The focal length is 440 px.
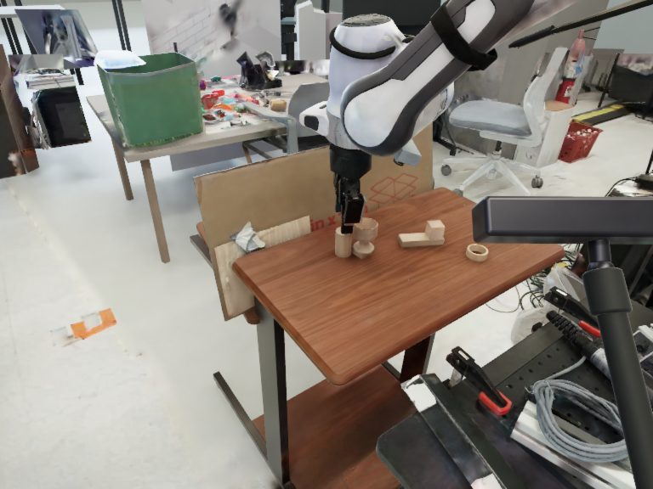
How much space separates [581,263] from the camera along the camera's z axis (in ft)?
5.965

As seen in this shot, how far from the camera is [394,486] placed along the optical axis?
1.200m

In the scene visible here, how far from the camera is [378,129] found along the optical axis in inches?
20.45

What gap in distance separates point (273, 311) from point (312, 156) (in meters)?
0.341

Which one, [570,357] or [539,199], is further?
[570,357]

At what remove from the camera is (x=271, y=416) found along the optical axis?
107.6 centimetres

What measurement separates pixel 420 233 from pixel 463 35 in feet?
1.728

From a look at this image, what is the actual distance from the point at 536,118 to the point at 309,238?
187.5 centimetres

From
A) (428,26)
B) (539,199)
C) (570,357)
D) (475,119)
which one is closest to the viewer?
(539,199)

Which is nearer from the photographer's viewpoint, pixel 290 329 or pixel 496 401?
pixel 496 401

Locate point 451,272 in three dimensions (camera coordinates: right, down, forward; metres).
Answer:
(0.237, 0.052, 0.842)

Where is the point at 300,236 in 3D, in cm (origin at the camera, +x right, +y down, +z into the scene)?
(-5.4, -1.7, 93.1)

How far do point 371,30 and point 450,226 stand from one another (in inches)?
20.58

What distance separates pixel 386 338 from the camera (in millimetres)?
695

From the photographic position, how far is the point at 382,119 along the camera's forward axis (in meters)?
0.512

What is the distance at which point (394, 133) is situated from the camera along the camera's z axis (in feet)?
1.702

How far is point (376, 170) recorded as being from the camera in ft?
3.344
